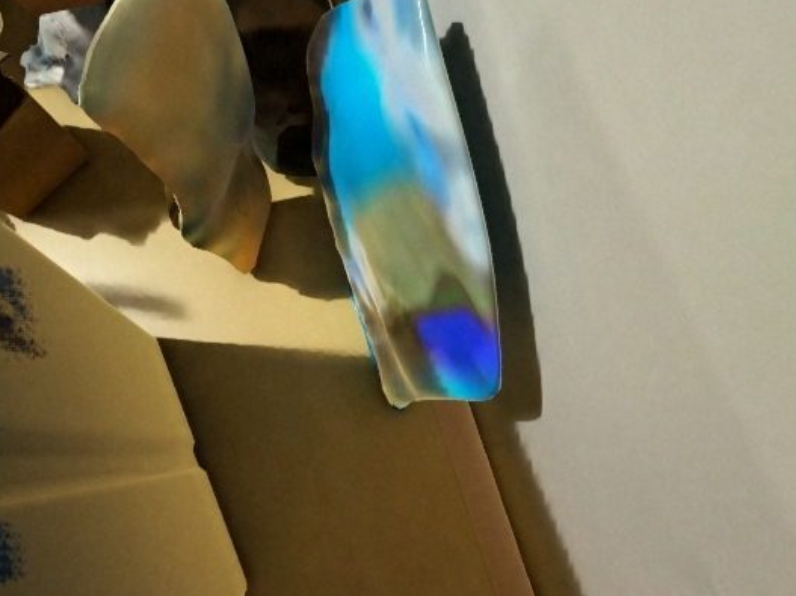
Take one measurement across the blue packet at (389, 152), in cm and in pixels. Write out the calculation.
Physical size ≈ 17.7 cm
Edge pixels: (349, 0), (456, 399)
Size in pixels = √((456 − 349)² + (399 − 0)²) = 413 px
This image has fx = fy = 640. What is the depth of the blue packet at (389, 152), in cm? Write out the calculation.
Distance = focal length × physical size / size in pixels = 640 × 17.7 / 413 = 27.4 cm
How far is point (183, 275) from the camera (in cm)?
45.3
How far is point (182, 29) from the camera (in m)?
0.26
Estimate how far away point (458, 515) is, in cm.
41.4
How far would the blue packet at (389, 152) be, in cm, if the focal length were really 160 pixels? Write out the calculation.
Distance = focal length × physical size / size in pixels = 160 × 17.7 / 413 = 6.9 cm
